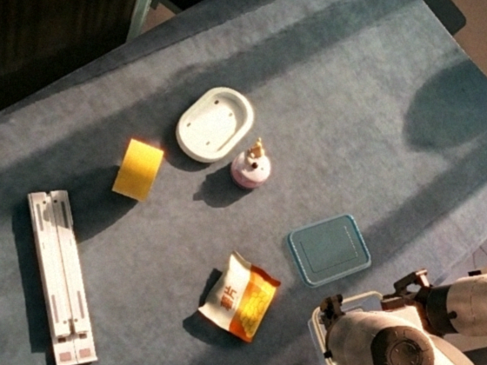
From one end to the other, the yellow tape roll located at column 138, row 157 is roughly 0.088 metres.
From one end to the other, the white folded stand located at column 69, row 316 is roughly 0.269 metres.
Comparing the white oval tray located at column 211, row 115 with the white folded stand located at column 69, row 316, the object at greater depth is the white oval tray.
